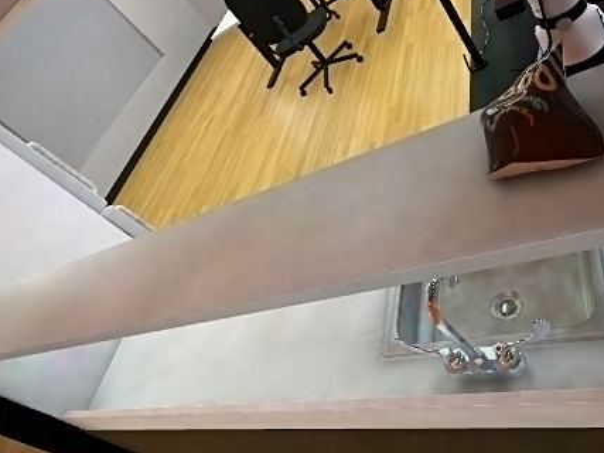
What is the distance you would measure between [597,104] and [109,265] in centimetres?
91.3

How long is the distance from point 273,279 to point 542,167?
362 mm

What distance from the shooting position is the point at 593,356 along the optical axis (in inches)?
32.79

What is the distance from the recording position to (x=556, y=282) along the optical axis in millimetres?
1061

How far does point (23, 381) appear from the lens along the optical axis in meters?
1.694

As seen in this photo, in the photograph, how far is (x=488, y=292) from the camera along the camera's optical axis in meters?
1.159

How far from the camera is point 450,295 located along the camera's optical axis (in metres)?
1.222

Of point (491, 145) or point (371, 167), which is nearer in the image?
point (491, 145)

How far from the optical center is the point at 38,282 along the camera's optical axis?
1259 millimetres

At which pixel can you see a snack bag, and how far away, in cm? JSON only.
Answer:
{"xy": [515, 142], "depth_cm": 47.6}

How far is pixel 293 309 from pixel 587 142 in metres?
1.042

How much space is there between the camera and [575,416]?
2.496ft

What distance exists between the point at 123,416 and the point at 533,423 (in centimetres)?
107.0

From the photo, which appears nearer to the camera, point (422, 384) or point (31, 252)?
point (422, 384)

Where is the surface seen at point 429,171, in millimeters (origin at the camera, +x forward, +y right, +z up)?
(586, 155, 66)

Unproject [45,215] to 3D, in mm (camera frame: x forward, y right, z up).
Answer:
(1843, -905, 44)

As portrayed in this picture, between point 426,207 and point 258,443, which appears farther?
point 258,443

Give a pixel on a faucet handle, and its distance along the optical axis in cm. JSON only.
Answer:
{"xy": [536, 334], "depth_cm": 83.6}

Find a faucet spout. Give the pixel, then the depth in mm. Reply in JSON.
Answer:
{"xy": [432, 286], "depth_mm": 825}

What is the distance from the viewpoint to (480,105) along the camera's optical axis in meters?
1.352
